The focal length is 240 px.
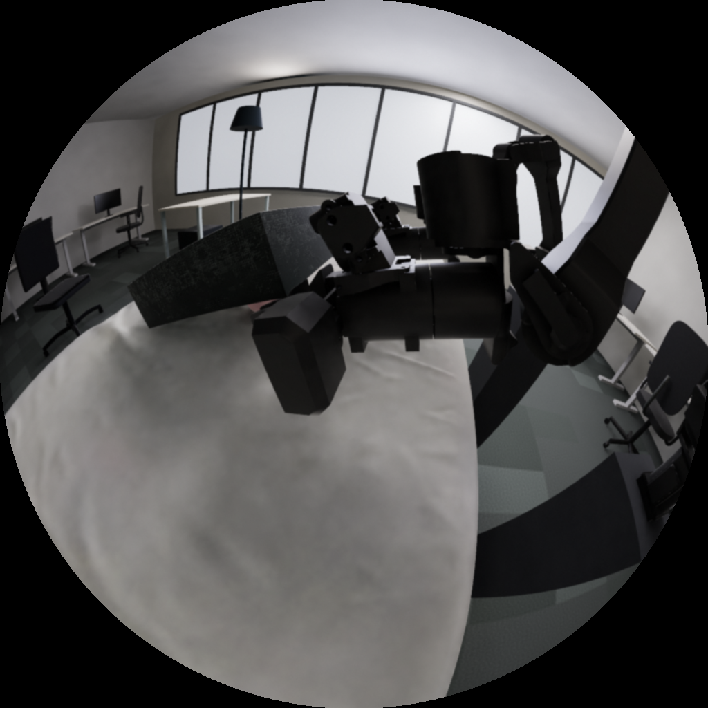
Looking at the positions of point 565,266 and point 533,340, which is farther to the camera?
point 533,340

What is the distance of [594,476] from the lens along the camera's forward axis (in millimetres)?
167

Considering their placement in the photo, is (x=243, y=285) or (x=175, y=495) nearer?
(x=175, y=495)

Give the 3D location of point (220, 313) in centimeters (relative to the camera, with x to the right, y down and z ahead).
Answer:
(-20.6, -6.2, 33.5)

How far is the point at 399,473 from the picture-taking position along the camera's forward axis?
19.2cm

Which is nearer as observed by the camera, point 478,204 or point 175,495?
point 478,204

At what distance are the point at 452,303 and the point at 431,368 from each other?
0.178m

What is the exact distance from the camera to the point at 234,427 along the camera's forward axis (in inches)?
7.87

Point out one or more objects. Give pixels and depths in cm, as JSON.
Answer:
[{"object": "open box", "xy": [272, 258], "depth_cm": 17.9}]

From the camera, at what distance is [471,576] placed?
0.389ft

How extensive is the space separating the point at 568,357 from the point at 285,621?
0.243 m

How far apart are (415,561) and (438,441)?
0.120m

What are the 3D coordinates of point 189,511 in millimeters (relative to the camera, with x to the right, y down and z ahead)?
(-127, 121, 130)

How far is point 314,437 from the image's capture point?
0.687ft

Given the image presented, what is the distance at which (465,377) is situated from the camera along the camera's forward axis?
30.7cm

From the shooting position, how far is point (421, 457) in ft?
0.680

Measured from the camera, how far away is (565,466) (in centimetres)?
96.1

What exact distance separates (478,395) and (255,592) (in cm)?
65.0
